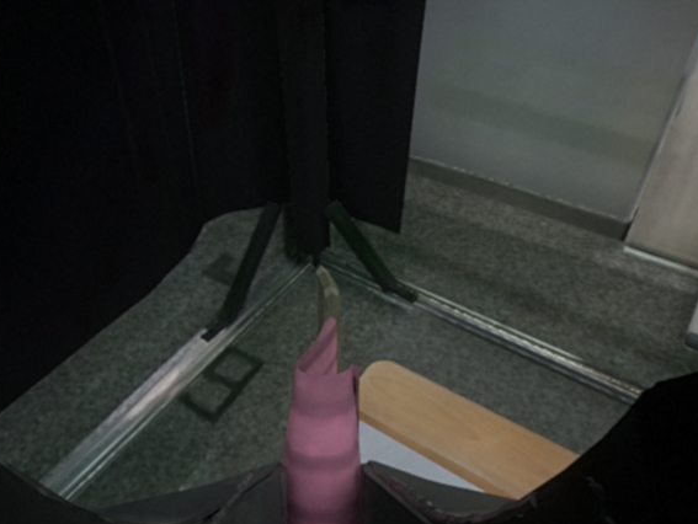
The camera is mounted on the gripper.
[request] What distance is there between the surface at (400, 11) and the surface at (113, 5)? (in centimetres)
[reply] Around 55.8 cm.
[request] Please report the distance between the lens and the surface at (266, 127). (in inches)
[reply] Depth: 60.6 in.
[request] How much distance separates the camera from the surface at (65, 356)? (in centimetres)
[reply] 128.1 cm.
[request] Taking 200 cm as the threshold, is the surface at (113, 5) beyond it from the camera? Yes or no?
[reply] no
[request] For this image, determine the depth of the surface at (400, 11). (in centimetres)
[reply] Around 120.6 cm.
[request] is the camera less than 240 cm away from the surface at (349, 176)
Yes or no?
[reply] yes
